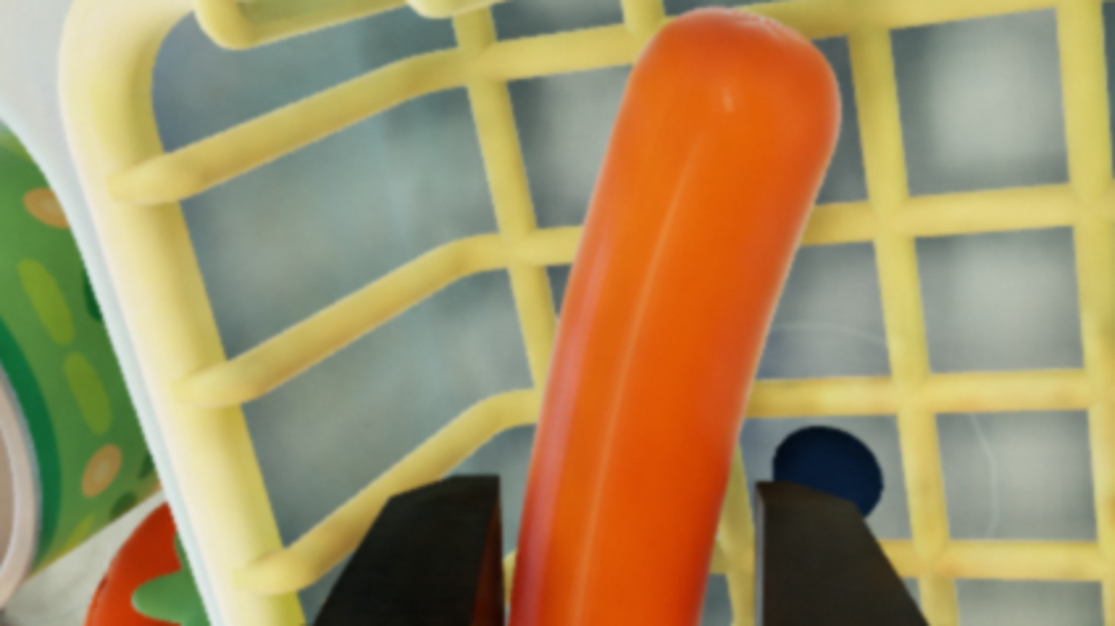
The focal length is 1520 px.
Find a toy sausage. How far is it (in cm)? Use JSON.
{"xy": [661, 248], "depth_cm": 17.3}
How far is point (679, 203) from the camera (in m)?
0.170
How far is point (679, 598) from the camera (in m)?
0.193
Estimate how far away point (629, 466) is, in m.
0.183
